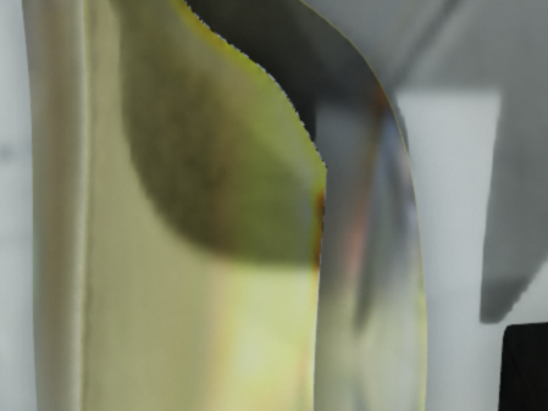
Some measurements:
In this image, the depth of the curled yellow sheet at x=253, y=281 is roughly 8.1 centimetres.
From point x=369, y=314 to the curled yellow sheet at x=253, y=281 it is 2.0 centimetres.
The camera is separated from point x=369, y=314 by 9.4 centimetres.
Point x=271, y=50 is at a depth of 9.7 centimetres.
From where the picture was taken, point x=259, y=323 is about 8.2 centimetres away.
The distance between the camera and point x=78, y=367 comes out to 9.9 centimetres.
